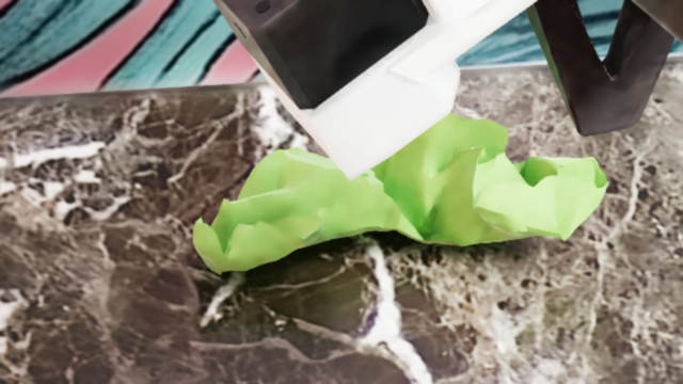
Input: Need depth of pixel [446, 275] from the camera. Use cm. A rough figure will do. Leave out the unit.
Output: 64
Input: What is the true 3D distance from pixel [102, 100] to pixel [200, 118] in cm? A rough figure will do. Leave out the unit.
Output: 3
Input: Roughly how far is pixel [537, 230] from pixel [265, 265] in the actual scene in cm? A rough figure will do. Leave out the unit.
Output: 7
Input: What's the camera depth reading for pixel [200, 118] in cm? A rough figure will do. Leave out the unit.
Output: 71
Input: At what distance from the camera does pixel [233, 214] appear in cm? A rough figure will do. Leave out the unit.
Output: 64
